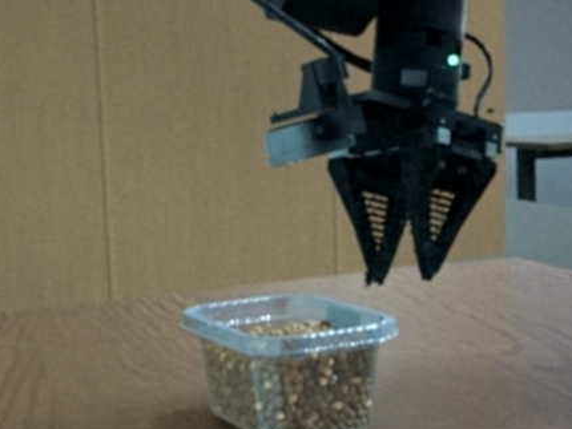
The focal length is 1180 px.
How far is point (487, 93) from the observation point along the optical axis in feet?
5.146

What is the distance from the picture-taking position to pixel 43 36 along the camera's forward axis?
130.2 cm

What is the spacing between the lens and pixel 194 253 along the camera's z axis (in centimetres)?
140.1

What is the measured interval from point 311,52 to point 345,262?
0.264 m

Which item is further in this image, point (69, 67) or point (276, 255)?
point (276, 255)

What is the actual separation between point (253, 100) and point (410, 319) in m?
0.377

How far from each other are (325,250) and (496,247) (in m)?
0.268

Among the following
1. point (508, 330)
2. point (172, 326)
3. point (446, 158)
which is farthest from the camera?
point (172, 326)

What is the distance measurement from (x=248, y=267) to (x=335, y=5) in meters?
0.735

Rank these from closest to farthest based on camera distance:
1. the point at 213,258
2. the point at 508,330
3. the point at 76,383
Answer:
the point at 76,383
the point at 508,330
the point at 213,258

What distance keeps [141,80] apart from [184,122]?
7.0 centimetres

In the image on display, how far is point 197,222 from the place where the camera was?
139.9 cm

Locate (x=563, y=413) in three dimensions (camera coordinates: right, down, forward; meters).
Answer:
(0.190, 0.137, 0.809)

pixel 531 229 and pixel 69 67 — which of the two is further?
pixel 531 229

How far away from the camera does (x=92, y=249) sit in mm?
1349

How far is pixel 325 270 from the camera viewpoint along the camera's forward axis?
1.475 m

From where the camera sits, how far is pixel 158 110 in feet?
4.482

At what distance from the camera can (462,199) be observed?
729 millimetres

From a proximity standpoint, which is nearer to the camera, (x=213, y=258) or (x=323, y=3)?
(x=323, y=3)

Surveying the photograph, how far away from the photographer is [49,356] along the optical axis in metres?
1.066

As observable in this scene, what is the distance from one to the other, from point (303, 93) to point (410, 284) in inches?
28.42

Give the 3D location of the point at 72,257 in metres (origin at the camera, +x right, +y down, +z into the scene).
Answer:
(-0.242, 0.048, 1.340)

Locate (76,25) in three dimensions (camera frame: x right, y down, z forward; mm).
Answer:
(-232, -209, 1317)
